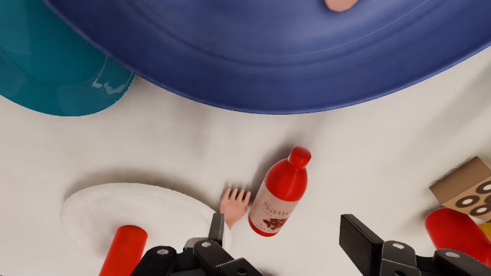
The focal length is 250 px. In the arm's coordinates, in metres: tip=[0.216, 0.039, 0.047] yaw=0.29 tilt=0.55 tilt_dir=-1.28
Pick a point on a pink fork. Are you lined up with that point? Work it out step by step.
Pink fork: at (233, 204)
Spot straight below the gripper: (274, 181)
Error right in the picture ~ -0.031 m
Error up in the picture ~ -0.059 m
Picture right, in the arm's axes = (cos(yaw), sin(yaw)) = (cos(0.29), sin(0.29)) = (0.958, 0.286)
Picture up, in the arm's axes = (-sin(yaw), cos(yaw)) = (-0.286, 0.958)
Move = error right * picture right + error up * picture up = -0.031 * (0.958, 0.286) + (-0.059) * (-0.286, 0.958) = (-0.013, -0.065) m
Goal = tip + move = (0.216, 0.039) + (-0.013, -0.065) = (0.203, -0.026) m
Length of the move = sqrt((-0.013)**2 + (-0.065)**2) = 0.066 m
Lined up (within 0.02 m)? 0.066 >= 0.02, so no
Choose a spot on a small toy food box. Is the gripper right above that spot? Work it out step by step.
Small toy food box: at (474, 189)
Spot straight below the gripper: (274, 181)
Error right in the picture ~ 0.160 m
Error up in the picture ~ -0.014 m
Picture right, in the arm's axes = (cos(yaw), sin(yaw)) = (cos(0.29), sin(0.29)) = (0.958, 0.286)
Picture up, in the arm's axes = (-sin(yaw), cos(yaw)) = (-0.286, 0.958)
Move = error right * picture right + error up * picture up = 0.160 * (0.958, 0.286) + (-0.014) * (-0.286, 0.958) = (0.157, 0.032) m
Goal = tip + move = (0.216, 0.039) + (0.157, 0.032) = (0.373, 0.071) m
Length of the move = sqrt(0.157**2 + 0.032**2) = 0.160 m
Lined up (within 0.02 m)? 0.160 >= 0.02, so no
